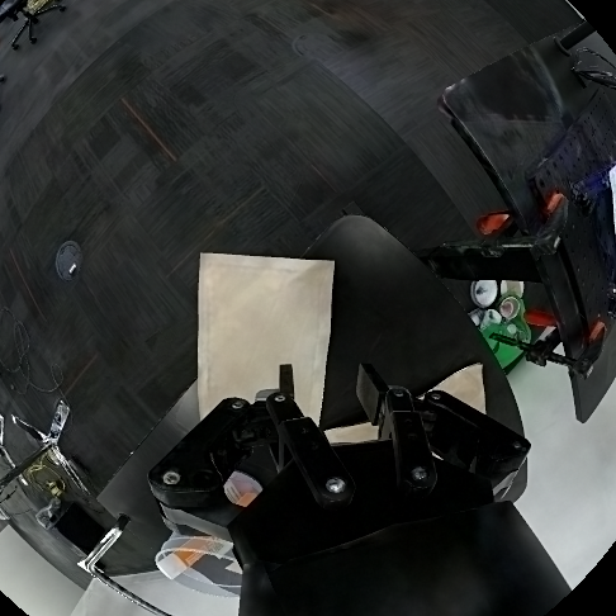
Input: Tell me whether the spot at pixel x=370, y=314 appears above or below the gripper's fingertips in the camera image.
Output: above
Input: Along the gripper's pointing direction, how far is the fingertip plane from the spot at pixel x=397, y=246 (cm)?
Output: 6.3 centimetres
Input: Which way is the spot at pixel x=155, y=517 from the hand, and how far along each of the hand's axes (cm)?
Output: left by 19.1 centimetres, down by 24.8 centimetres, forward by 4.9 centimetres
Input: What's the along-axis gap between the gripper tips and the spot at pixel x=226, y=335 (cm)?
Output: 6.1 centimetres
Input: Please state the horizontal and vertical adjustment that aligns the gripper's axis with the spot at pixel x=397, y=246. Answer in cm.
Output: right by 6.9 centimetres, up by 8.0 centimetres
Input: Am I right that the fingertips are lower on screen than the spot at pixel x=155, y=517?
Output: no
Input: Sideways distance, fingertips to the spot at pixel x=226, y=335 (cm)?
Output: left by 7.0 centimetres
